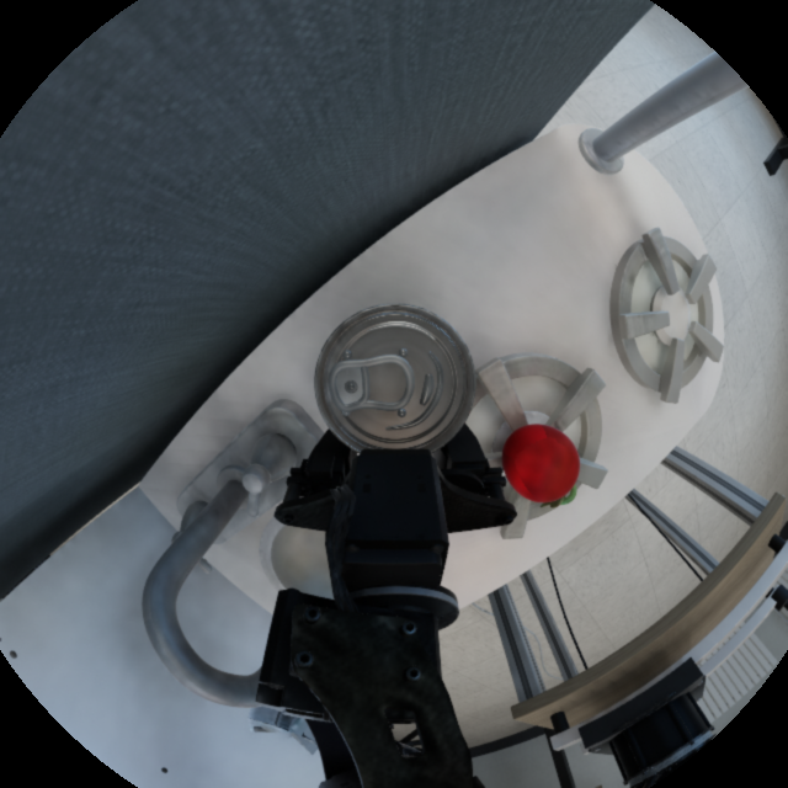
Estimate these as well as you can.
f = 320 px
the move, not forward, that aims the claw at the spot at (709, 323)?
A. 0.287 m to the left and 0.073 m up B. 0.287 m to the left and 0.073 m down C. 0.287 m to the right and 0.073 m up D. 0.287 m to the right and 0.073 m down
C
Starting from the current fingertip position, how should the arm move in the gripper frame to reach the spot at (479, 376)?
A. 0.050 m to the left, 0.027 m up and 0.024 m forward B. 0.050 m to the right, 0.027 m down and 0.024 m forward C. 0.050 m to the right, 0.027 m up and 0.024 m forward D. 0.050 m to the left, 0.027 m down and 0.024 m forward
C
The gripper must shift which way to line up with the spot at (192, 352), left or right?
A. left B. right
A
